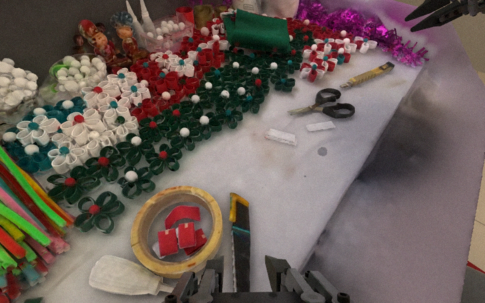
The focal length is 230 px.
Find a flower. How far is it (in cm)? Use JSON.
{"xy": [138, 179], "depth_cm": 27.1}
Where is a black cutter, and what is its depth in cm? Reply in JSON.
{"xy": [240, 284], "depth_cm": 21.4}
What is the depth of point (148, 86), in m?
0.38
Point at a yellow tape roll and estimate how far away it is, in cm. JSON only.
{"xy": [141, 234], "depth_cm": 22.6}
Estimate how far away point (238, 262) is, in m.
0.23
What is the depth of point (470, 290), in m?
0.51
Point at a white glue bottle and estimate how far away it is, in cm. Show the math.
Position in the image: (136, 275)
Edge pixels: (92, 268), (149, 284)
Apparent span = sqrt((149 - 92)^2 + (284 - 268)^2) = 59 px
Actual span ≈ 5.3 cm
Distance from the camera = focal length * actual span / apparent span = 230 * 5.3 / 59 = 20.7 cm
